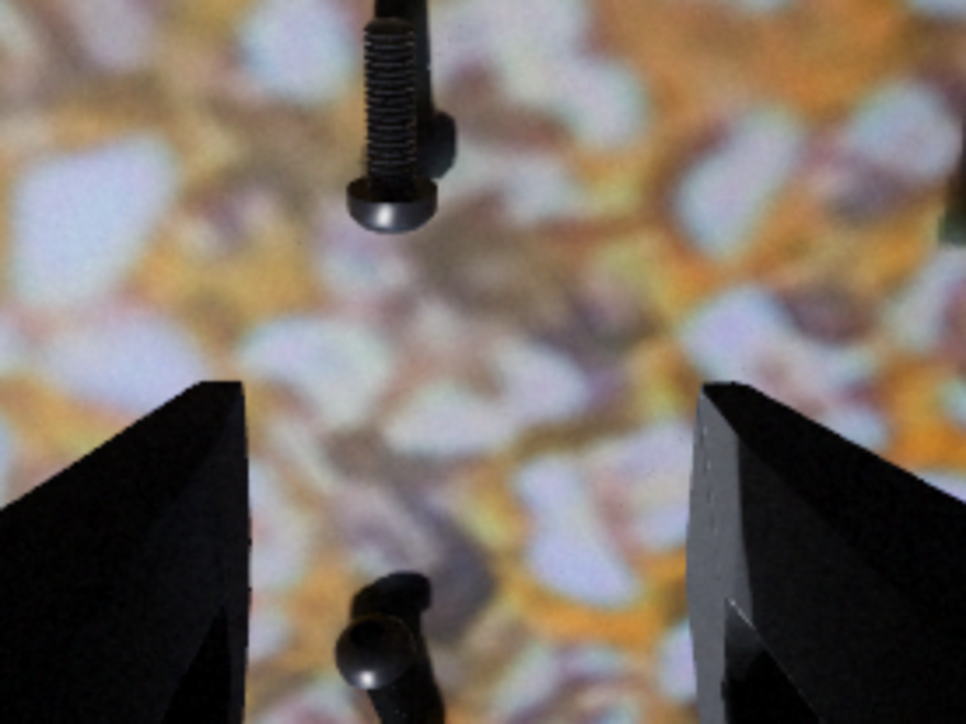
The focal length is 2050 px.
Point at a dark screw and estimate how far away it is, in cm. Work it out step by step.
Position in the image: (400, 183)
Edges: (392, 17), (392, 233)
Apparent size = 233 − 17 = 216 px
Physical size ≈ 1.6 cm
Depth = focal length × physical size / apparent size = 2050 × 1.6 / 216 = 15.2 cm
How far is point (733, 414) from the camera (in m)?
0.109
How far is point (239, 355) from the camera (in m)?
0.169
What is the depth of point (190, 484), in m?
0.096
